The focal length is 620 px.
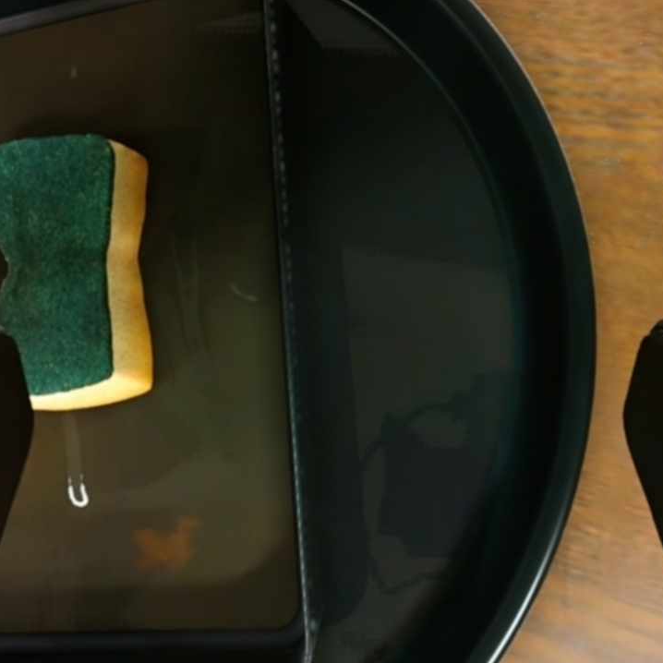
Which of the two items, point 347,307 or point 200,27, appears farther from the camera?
point 200,27

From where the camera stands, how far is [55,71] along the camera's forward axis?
0.831ft

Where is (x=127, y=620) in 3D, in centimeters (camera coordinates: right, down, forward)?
(-6.9, 9.8, 21.0)

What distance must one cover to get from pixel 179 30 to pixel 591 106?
156mm

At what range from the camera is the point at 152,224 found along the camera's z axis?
0.757 feet

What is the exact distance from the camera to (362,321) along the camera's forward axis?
8.54 inches

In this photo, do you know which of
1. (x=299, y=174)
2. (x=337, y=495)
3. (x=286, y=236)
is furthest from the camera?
(x=299, y=174)

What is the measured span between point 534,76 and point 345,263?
0.308 feet

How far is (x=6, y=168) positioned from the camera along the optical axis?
0.222m

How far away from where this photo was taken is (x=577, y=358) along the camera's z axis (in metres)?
0.178

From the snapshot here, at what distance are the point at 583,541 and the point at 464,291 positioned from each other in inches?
3.46

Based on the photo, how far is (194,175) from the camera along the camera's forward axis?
231 mm

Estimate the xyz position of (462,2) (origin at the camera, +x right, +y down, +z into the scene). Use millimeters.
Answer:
(43, -107, 203)

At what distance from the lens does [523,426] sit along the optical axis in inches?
7.68

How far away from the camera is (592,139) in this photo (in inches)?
8.33

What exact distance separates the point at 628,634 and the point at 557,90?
0.588 ft

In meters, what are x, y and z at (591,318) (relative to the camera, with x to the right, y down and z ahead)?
(0.075, -0.004, 0.179)

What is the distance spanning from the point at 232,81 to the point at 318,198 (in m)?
0.056

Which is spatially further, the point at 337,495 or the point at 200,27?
the point at 200,27

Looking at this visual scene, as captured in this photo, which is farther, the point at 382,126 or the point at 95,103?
the point at 95,103

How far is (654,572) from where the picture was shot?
18.7cm

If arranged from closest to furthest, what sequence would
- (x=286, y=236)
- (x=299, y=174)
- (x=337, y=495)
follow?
(x=286, y=236)
(x=337, y=495)
(x=299, y=174)

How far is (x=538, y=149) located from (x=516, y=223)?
0.083ft
